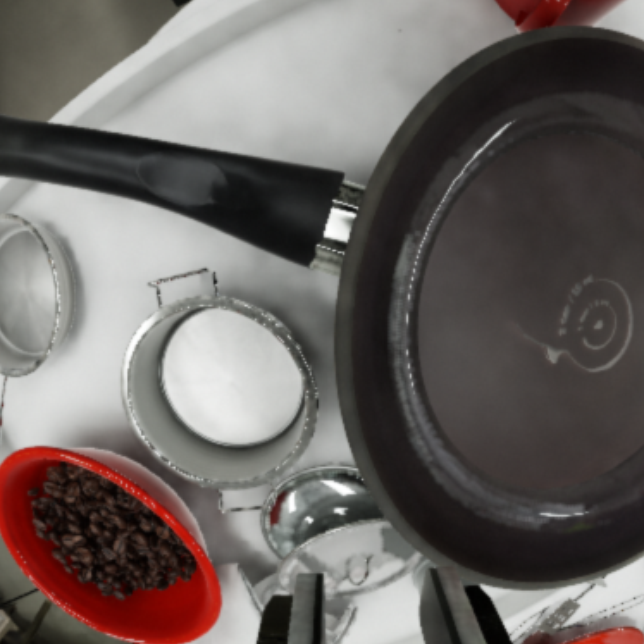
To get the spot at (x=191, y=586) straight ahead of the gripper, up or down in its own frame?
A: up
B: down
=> B: down
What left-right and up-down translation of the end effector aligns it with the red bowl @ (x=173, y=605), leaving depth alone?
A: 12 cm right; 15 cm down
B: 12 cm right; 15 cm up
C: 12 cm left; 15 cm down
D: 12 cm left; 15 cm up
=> C: 12 cm left; 15 cm down
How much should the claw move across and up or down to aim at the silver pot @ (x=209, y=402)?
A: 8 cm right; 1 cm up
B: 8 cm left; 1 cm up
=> B: 8 cm left; 1 cm up
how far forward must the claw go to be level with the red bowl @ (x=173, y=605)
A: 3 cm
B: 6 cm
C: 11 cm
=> C: 11 cm
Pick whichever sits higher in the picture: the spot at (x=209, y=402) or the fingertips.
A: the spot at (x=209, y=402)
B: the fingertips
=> A: the spot at (x=209, y=402)
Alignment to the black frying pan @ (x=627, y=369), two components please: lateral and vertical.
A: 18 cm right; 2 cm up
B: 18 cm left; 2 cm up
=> A: 18 cm right; 2 cm up
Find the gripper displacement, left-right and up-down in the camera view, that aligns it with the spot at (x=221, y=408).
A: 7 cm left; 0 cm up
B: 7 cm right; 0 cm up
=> A: 7 cm left; 0 cm up
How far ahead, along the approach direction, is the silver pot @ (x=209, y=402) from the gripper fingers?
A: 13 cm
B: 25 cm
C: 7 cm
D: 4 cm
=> A: 13 cm
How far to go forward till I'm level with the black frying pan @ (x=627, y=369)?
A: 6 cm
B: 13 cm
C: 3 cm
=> B: 13 cm
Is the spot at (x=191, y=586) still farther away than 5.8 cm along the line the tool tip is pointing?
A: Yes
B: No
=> A: Yes
